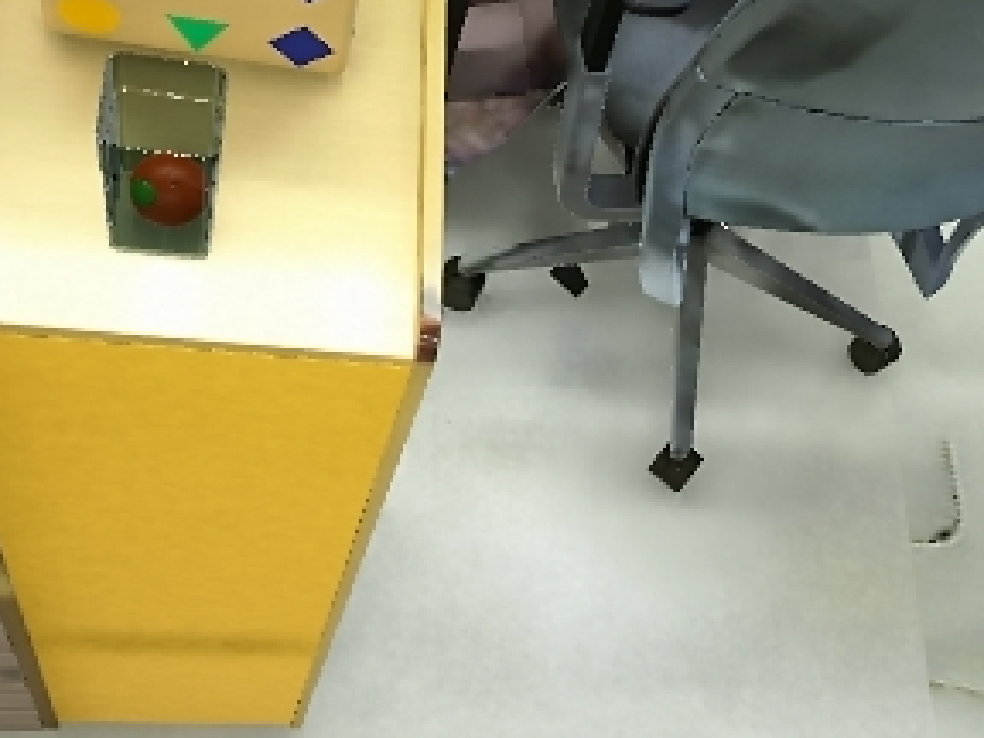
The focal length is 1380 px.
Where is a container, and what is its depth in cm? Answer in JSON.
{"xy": [172, 196], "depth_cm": 72.3}
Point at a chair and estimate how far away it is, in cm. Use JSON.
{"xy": [903, 97], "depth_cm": 134.1}
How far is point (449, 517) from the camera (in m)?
1.83
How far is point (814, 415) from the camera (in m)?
2.07
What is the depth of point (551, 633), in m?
1.80
